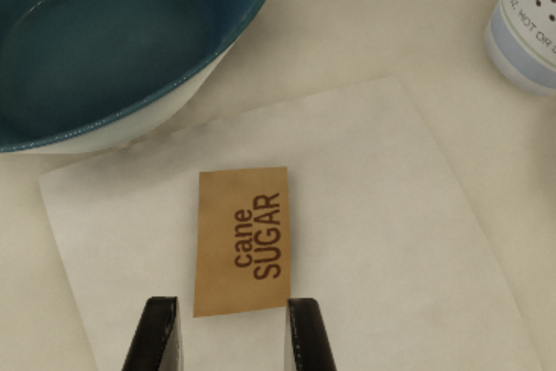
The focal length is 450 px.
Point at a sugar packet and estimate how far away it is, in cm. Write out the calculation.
Position in the image: (233, 239)
Opposite edges: (241, 169), (241, 311)
Size in the image = 311 - 169 = 142 px
True size: about 5.8 cm
Depth = focal length * true size / size in the image = 450 * 5.8 / 142 = 18.4 cm
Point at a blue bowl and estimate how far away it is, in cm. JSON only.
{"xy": [63, 32], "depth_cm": 20.7}
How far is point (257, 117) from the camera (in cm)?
19.5
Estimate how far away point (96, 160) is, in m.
0.189
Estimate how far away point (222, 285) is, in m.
0.174
